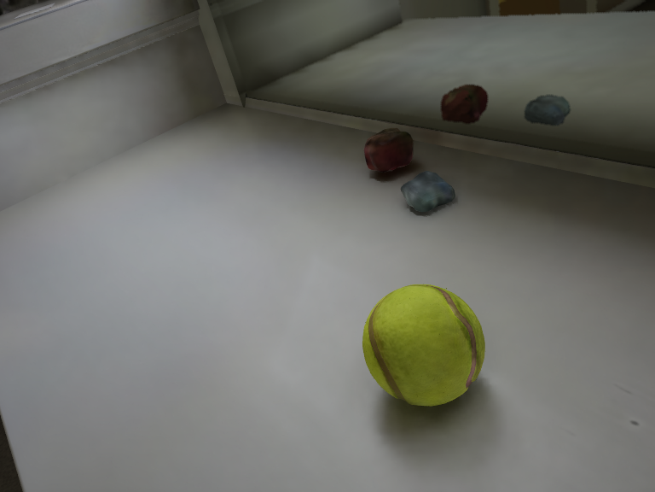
Quick one: depth of pixel 565,390 (inches)?
11.0
Out of pixel 300,216 and pixel 384,353, which is closer in?
pixel 384,353
Is pixel 612,251 less than 30in from the camera?
yes
For this image, determine the depth of the tennis ball seen at 443,337. I need it in inches.
10.2
Depth to pixel 336,102, please. I need it in inches.
26.0
How much distance lies between pixel 300,216 and the tennis ball seen at 443,337, point to point (inches)?
10.7
Compute the depth of pixel 486,354 in camera coordinates. I need it in inches.
12.3
How much distance separates the camera from pixel 28,390 (inches)?
15.4
